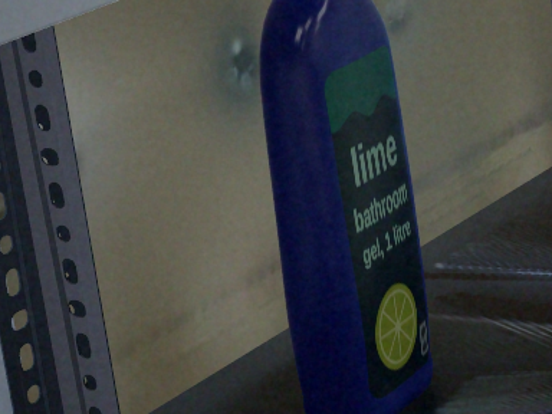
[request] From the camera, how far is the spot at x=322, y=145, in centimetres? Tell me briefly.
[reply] Relative to the camera, the spot at x=322, y=145 sits at a depth of 111.7 cm.
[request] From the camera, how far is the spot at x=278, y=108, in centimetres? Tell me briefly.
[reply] Relative to the camera, the spot at x=278, y=108 sits at a depth of 111.6 cm.
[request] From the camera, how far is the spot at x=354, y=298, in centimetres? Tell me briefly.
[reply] Relative to the camera, the spot at x=354, y=298 sits at a depth of 113.9 cm.
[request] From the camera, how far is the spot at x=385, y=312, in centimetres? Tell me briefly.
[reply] Relative to the camera, the spot at x=385, y=312 sits at a depth of 115.9 cm.
